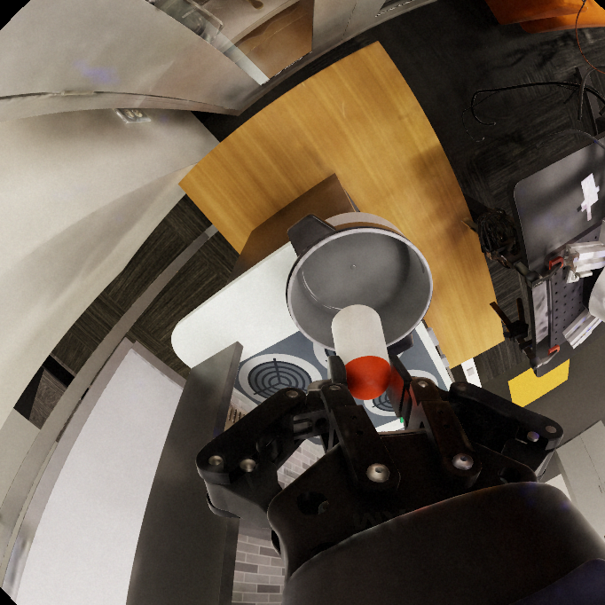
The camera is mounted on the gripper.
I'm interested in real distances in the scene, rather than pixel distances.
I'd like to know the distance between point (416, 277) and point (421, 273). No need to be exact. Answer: Somewhere around 0.02 m.
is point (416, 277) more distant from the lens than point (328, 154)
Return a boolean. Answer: False
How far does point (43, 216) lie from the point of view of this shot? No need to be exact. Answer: I'd say 0.25 m.
